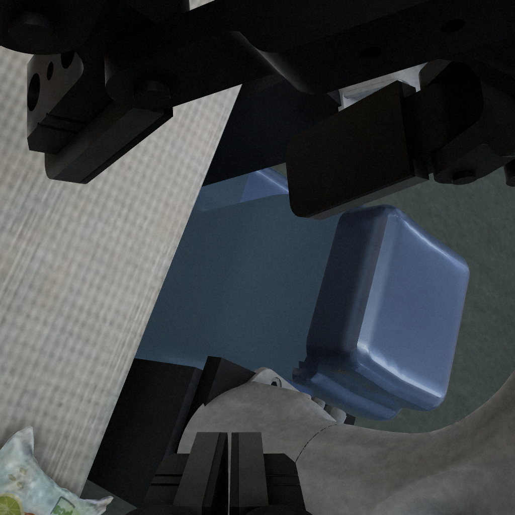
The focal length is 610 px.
Q: what move, relative to the hand itself, reaches the spot at (33, 162)
A. 18 cm right; 10 cm down; 40 cm forward
B. 18 cm left; 10 cm down; 40 cm forward
C. 18 cm right; 10 cm up; 40 cm forward
D. 18 cm left; 10 cm up; 40 cm forward
A: D
Q: For the next grasp on the spot at (477, 435), shift left or shift right?
A. right
B. left
A: A
Q: Please say whether the spot at (108, 371) lies to the right of the robot's hand.
A. Yes
B. No
A: B
Q: If the hand keeps moving straight where it points, how far until the fingertips are level with the spot at (108, 371)?
A. 27 cm
B. 94 cm
C. 62 cm
D. 41 cm
A: D
Q: Robot, how far forward along the approach axis is the spot at (477, 435) from your fingertips?
A. 23 cm
B. 55 cm
C. 36 cm
A: A
